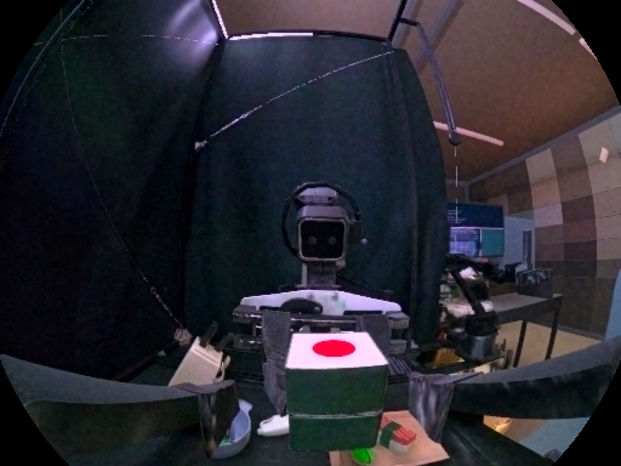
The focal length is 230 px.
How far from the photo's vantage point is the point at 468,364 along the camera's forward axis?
46.4 centimetres

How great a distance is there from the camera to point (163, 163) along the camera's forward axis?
0.556 metres

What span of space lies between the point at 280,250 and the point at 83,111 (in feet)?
2.204

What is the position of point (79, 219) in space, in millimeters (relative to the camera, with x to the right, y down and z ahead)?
(-431, -26, 277)

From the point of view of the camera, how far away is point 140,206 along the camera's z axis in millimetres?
473

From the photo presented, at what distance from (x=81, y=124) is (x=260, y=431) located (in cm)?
63.7

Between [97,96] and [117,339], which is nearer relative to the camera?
[97,96]

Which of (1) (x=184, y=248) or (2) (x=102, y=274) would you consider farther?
(1) (x=184, y=248)

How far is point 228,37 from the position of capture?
74.2 cm

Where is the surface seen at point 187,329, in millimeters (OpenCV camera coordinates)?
(-418, 327, 661)

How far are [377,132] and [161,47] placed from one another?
0.740 m

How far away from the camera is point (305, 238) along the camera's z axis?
20.7 cm

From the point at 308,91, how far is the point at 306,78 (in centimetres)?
7.1

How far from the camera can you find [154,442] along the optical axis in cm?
19.9

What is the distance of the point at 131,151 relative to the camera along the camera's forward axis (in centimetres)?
41.1

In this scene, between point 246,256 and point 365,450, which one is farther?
point 246,256

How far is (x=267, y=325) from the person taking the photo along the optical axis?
5.47 inches
